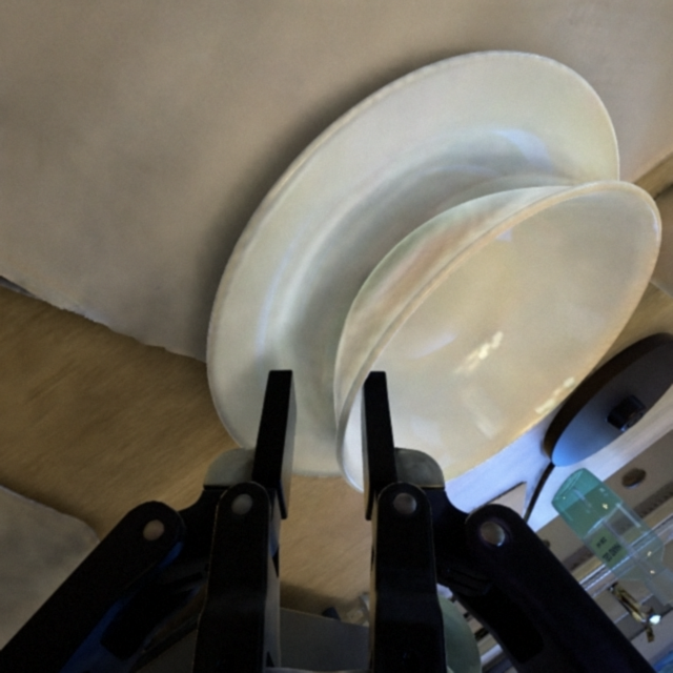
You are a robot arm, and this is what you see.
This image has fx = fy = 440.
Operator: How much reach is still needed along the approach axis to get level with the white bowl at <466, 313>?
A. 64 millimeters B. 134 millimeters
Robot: A
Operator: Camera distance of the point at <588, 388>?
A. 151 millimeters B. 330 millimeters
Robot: B
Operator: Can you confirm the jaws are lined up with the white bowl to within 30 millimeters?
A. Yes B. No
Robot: B
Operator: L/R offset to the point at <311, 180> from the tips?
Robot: 3 millimeters left.
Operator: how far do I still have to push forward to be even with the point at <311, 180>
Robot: 17 millimeters.
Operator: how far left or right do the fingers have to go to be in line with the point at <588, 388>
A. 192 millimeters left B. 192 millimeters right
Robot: B
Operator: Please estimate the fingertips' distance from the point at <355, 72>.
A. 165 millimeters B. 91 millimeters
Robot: B
